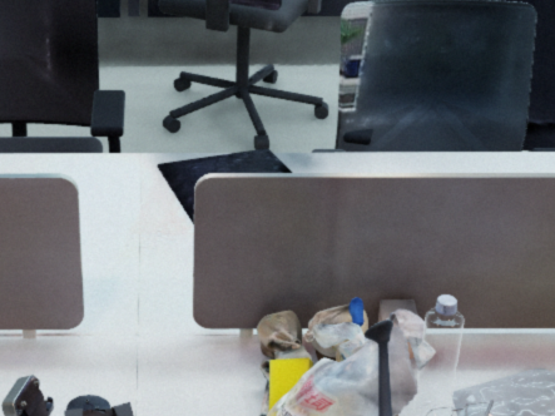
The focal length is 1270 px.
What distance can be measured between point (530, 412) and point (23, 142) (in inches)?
73.02

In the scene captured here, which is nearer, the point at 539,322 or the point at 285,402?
the point at 285,402

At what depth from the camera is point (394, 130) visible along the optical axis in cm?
329.6

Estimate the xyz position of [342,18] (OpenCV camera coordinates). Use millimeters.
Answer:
(158, -464, 3165)

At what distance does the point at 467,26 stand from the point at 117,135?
0.92m

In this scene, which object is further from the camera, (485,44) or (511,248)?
(485,44)

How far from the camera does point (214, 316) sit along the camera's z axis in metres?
2.32

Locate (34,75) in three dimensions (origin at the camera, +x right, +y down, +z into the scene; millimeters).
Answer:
(-674, -368, 3516)

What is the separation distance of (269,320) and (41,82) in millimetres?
1521

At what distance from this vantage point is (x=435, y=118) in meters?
3.29

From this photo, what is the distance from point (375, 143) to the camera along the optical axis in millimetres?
3305

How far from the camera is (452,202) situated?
7.330 ft

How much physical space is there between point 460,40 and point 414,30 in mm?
119

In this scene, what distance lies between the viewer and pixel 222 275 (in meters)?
2.28

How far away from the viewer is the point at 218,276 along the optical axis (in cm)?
227.6

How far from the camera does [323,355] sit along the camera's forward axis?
2263 millimetres

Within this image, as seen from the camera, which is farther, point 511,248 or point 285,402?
point 511,248
